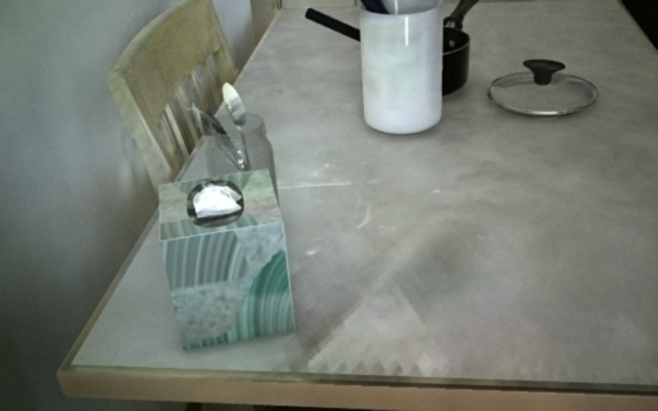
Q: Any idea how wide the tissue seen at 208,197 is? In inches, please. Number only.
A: 1.1
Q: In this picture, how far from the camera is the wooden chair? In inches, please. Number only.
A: 48.7
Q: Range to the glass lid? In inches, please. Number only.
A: 46.2
